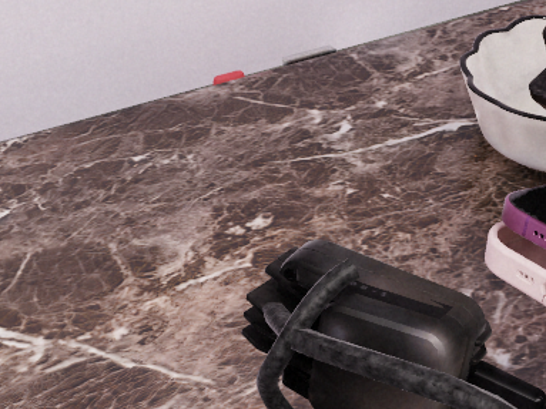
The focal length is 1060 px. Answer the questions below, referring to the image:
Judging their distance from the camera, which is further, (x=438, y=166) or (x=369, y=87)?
(x=369, y=87)

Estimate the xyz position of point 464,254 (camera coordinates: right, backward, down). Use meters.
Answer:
(0.099, -0.556, 0.026)

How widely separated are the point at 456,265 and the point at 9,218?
0.261 m

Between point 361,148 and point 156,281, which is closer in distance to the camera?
point 156,281

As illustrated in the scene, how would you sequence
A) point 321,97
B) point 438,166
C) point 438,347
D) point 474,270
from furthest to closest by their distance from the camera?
point 321,97
point 438,166
point 474,270
point 438,347

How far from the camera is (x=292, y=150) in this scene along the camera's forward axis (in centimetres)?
65.7

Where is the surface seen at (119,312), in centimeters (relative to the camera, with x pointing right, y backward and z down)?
(-7.8, -54.4, 5.5)

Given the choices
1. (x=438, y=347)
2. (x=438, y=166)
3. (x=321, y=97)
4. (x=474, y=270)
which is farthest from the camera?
(x=321, y=97)

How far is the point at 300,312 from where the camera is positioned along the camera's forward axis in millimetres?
234

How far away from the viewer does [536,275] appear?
1.096 feet

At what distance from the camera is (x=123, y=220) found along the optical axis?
61.2 cm

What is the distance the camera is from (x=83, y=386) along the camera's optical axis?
1.646 feet

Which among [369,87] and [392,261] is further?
[369,87]

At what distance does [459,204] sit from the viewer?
1.945 ft

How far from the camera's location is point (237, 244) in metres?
0.582

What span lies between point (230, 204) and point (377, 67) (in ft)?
0.597

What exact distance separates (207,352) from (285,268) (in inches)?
10.26

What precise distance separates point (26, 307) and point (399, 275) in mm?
340

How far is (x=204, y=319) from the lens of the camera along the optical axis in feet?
1.748

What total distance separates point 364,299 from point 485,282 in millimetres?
302

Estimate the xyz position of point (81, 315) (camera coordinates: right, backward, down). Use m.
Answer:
(-0.097, -0.545, 0.057)

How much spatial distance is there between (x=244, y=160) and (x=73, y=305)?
154mm

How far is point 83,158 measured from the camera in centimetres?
67.2
